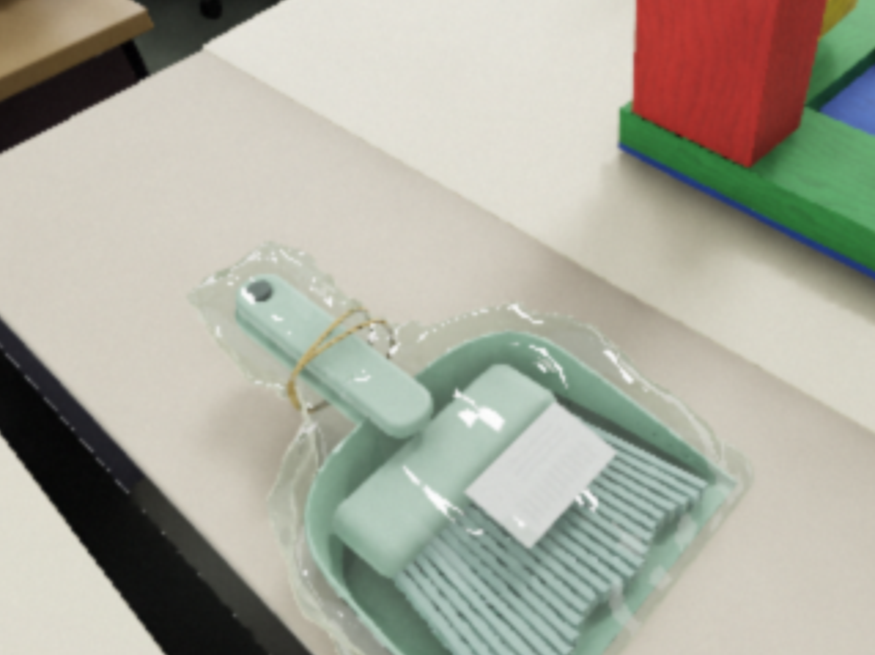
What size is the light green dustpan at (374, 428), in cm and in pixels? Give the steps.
Physical size ≈ 21.1 cm
Edge pixels: (193, 287), (636, 632)
Size in the image = √((636 − 193)² + (632 − 287)²) = 561 px
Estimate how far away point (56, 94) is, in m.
1.098
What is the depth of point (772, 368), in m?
0.351
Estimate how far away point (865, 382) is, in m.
0.343
